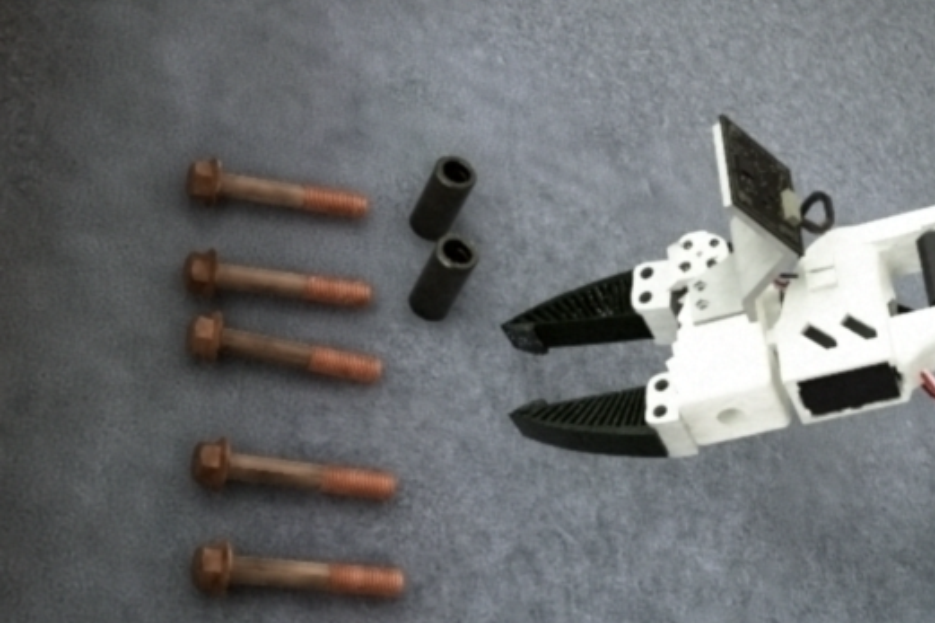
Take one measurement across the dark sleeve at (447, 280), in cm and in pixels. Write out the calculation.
Physical size: about 1.8 cm
Edges: (423, 267), (462, 288)
Apparent size = sqrt((462 - 423)^2 + (288 - 267)^2) = 44 px
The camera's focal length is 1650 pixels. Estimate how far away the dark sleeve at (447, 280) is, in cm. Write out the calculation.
Depth = focal length * physical size / apparent size = 1650 * 1.8 / 44 = 67.5 cm
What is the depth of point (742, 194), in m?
0.517
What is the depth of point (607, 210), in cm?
74.7
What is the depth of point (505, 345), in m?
0.677
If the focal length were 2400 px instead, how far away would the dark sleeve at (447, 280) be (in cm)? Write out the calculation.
Depth = focal length * physical size / apparent size = 2400 * 1.8 / 44 = 98.2 cm
